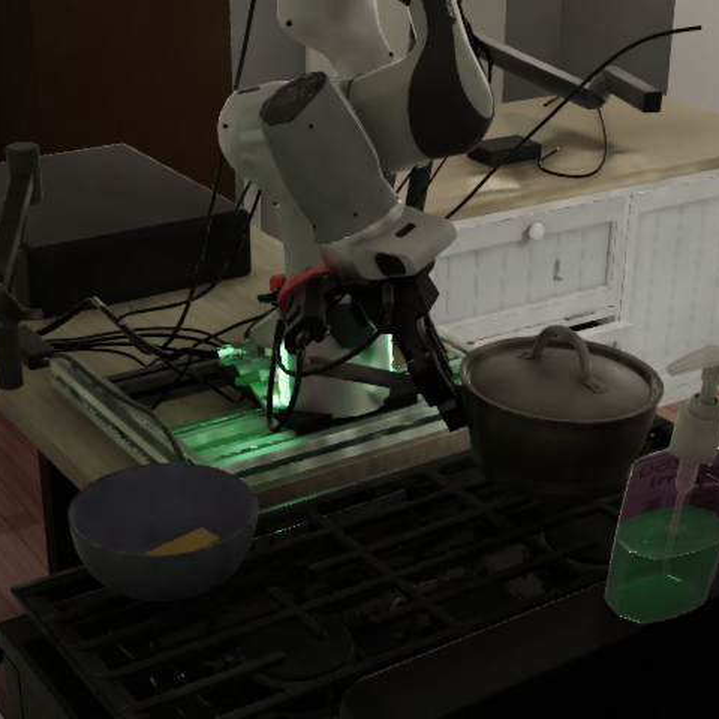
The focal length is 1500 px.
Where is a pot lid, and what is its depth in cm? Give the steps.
Position in the image: (608, 381)
Opposite edges: (460, 374), (658, 374)
Span in pixels = 658 - 460 = 198 px
Actual span: about 19.4 cm
Depth = focal length * actual span / span in pixels = 1500 * 19.4 / 198 = 147.0 cm
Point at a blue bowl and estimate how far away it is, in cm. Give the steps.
Position in the image: (223, 504)
Opposite edges: (70, 531), (254, 531)
Span in pixels = 254 - 70 = 184 px
Actual span: about 16.0 cm
Depth = focal length * actual span / span in pixels = 1500 * 16.0 / 184 = 130.4 cm
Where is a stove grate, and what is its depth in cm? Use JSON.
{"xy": [36, 595], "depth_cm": 134.3}
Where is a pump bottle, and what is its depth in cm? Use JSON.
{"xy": [664, 569], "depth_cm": 86.9}
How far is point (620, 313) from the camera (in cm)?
285.2
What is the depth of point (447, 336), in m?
2.039
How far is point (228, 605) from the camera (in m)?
1.419
